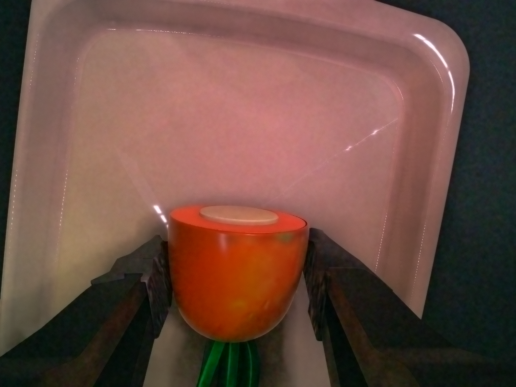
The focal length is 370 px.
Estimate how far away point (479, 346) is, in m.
0.148
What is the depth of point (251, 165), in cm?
13.6
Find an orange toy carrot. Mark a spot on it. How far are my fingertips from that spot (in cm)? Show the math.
Where the fingertips would meet: pixel (240, 248), depth ≈ 12.5 cm
Orange toy carrot: pixel (248, 260), depth ≈ 9.3 cm
Ahead = object depth - fingertip depth = 9.3 - 12.5 = -3.2 cm
Right of the fingertips ≈ 0.4 cm
Down from the fingertips ≈ -0.2 cm
Total distance = sqrt(ahead^2 + right^2 + down^2) = sqrt((-3.2)^2 + 0.4^2 + (-0.2)^2) = 3.2 cm
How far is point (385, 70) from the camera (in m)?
0.133
